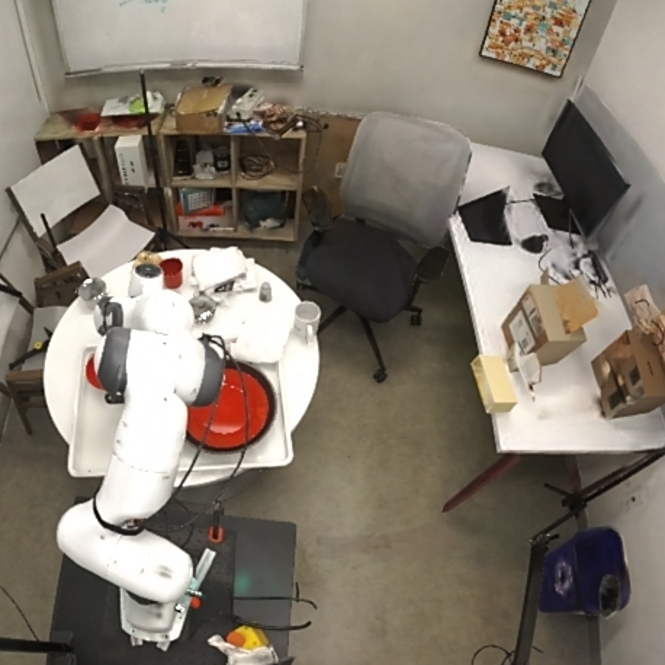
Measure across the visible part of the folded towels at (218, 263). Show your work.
Real size ≈ 17.0 cm
Opposite edges: (194, 274), (240, 255)
Apparent size = √((240 - 194)² + (274 - 255)²) = 50 px
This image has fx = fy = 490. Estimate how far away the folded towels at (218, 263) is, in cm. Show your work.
Depth = focal length · real size / apparent size = 490 · 17.0 / 50 = 166.6 cm
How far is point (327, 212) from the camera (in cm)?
197.6
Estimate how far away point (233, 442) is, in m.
1.374
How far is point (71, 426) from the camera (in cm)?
136.4
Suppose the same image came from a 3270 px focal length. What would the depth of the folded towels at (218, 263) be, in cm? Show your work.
Depth = focal length · real size / apparent size = 3270 · 17.0 / 50 = 1111.8 cm
